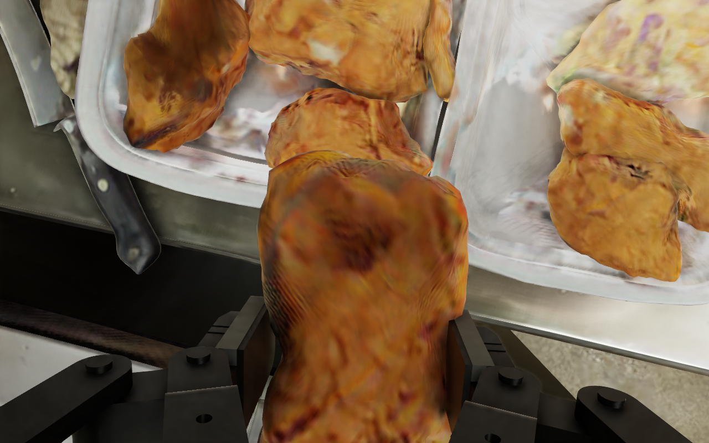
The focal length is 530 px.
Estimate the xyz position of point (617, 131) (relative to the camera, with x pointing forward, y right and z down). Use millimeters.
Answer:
(282, 140, -48)

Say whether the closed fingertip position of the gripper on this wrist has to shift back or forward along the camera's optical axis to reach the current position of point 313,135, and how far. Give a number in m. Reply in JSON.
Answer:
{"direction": "forward", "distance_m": 0.113}

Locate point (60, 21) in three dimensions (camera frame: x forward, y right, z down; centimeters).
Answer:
(29.1, -16.2, -11.0)

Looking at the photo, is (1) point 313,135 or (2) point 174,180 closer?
(1) point 313,135

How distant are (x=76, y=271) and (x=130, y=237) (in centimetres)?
21.0

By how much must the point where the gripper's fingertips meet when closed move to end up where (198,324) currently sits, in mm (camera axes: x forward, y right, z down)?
(293, -133, 53)

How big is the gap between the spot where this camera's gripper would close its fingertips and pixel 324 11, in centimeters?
17.3

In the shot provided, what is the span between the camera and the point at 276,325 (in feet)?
0.440

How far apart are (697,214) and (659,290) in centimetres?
4.8

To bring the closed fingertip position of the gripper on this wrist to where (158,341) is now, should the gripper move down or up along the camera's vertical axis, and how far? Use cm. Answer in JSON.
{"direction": "down", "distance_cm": 5.6}

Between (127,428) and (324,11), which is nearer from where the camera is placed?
(127,428)

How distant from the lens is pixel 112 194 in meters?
0.317

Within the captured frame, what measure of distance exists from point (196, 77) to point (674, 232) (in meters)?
0.267

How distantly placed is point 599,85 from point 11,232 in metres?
0.558

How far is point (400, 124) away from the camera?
0.281 m

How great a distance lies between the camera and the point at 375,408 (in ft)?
0.421

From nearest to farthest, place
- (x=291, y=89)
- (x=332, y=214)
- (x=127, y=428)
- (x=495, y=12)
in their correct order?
(x=127, y=428), (x=332, y=214), (x=495, y=12), (x=291, y=89)

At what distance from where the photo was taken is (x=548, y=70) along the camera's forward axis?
12.76 inches

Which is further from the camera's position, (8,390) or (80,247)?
(80,247)

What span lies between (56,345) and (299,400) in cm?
29.4

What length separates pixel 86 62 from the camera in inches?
11.16

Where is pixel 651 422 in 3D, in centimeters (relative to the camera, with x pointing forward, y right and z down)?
(9.7, 5.5, 3.7)

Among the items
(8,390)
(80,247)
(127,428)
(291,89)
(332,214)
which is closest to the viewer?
(127,428)

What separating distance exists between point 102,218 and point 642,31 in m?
0.340

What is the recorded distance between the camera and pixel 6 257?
0.473 metres

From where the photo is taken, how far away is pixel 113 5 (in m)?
0.281

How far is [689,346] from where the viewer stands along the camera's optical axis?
349 mm
